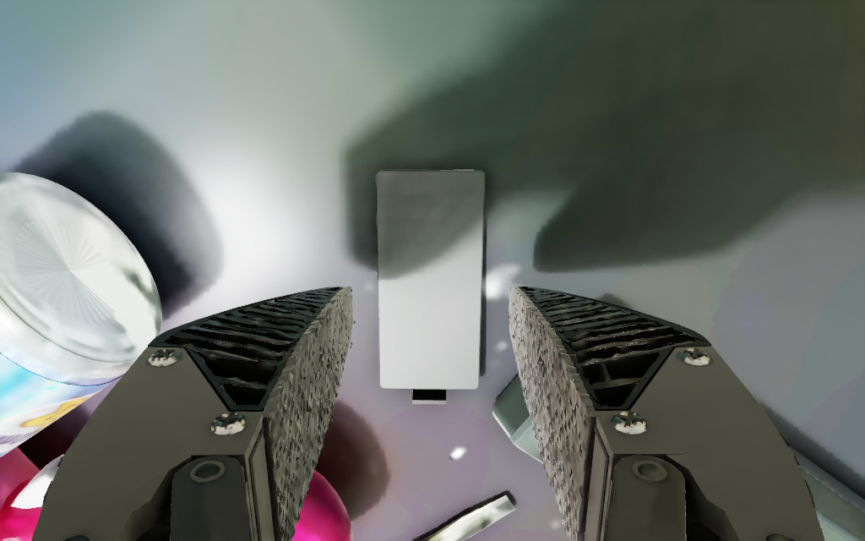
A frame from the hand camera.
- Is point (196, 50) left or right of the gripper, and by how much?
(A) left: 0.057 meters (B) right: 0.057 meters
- (A)
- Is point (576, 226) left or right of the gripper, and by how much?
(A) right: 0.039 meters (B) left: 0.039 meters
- (A)
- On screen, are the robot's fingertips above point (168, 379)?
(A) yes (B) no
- (A)
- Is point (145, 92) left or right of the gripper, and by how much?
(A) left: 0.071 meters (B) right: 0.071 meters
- (A)
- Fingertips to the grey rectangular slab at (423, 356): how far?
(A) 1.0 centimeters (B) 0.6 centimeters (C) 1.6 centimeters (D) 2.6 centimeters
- (D)
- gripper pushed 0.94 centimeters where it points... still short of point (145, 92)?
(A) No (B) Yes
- (B)
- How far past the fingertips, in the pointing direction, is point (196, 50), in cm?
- 2.0 centimeters
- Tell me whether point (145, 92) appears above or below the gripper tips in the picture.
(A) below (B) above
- (B)
